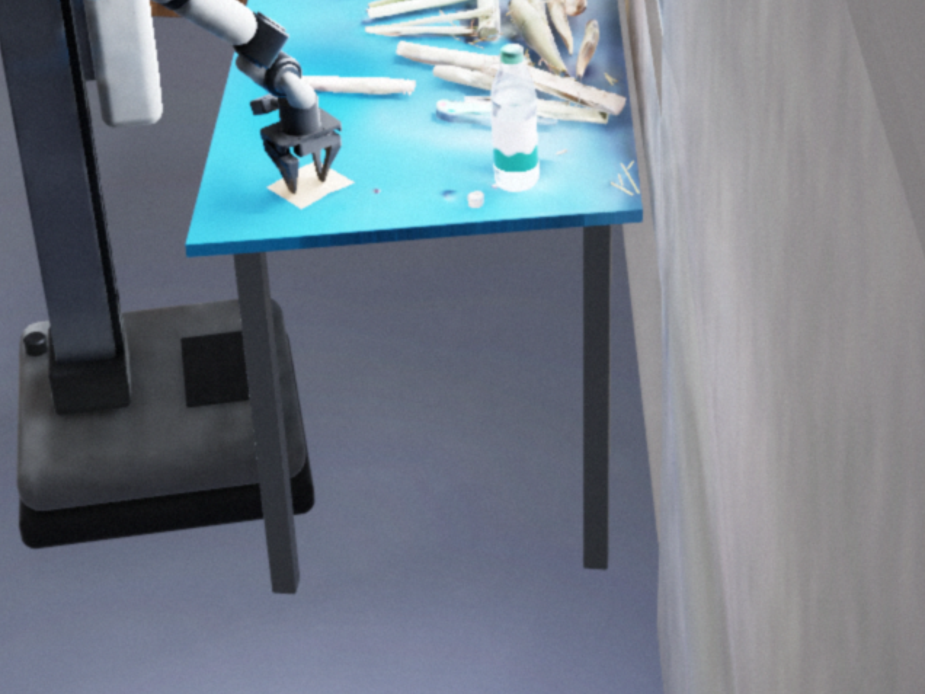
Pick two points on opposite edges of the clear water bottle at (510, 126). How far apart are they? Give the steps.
Actual span ≈ 6.3 cm
Edges: (491, 127), (536, 125)
Span in the image = sqrt((536 - 491)^2 + (127 - 125)^2) = 45 px
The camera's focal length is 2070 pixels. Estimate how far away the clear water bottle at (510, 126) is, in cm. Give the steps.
Depth = focal length * actual span / span in the image = 2070 * 6.3 / 45 = 289.8 cm
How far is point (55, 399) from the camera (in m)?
3.461
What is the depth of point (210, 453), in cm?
339.5
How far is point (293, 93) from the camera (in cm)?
287.4
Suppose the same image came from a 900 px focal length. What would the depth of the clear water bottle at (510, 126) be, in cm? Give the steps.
Depth = focal length * actual span / span in the image = 900 * 6.3 / 45 = 126.0 cm
